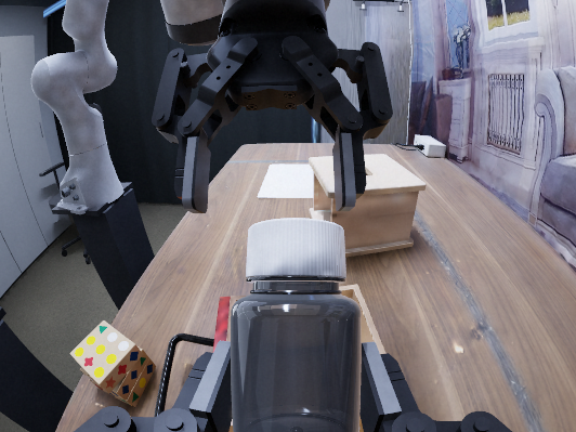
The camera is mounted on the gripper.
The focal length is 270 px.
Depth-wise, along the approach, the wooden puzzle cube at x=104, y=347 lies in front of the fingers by 7.5 centimetres.
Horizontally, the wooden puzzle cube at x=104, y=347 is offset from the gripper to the left.
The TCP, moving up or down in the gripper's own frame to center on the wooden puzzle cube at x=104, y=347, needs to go 8.7 centimetres down.
